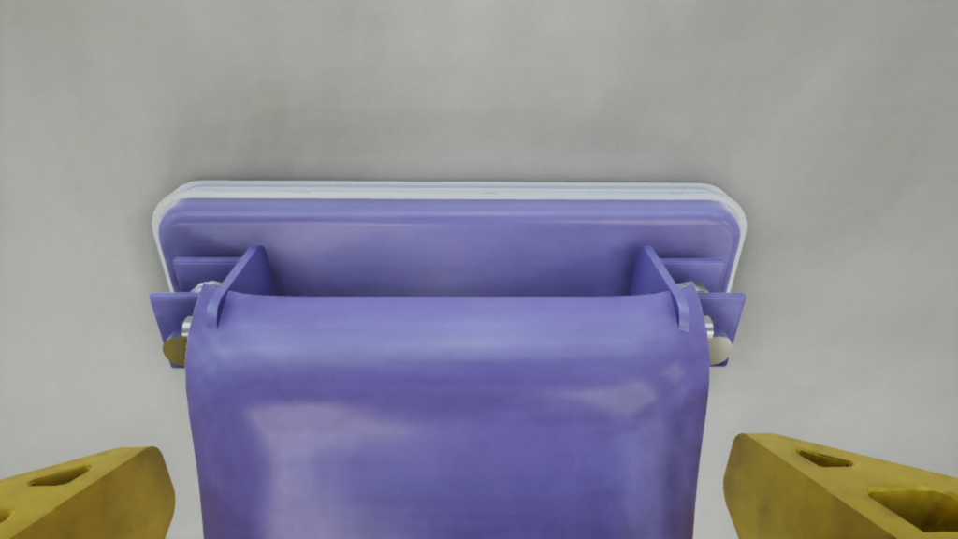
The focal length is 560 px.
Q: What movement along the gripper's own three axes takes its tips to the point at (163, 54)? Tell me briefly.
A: Estimate: 4.5 centimetres left, 6.2 centimetres up and 2.7 centimetres forward.
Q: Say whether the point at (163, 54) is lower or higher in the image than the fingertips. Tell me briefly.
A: The point at (163, 54) is higher in the image.
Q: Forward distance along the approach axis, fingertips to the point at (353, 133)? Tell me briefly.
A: Around 2.8 centimetres forward.
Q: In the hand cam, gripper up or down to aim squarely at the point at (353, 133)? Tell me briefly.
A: Up, in the image.
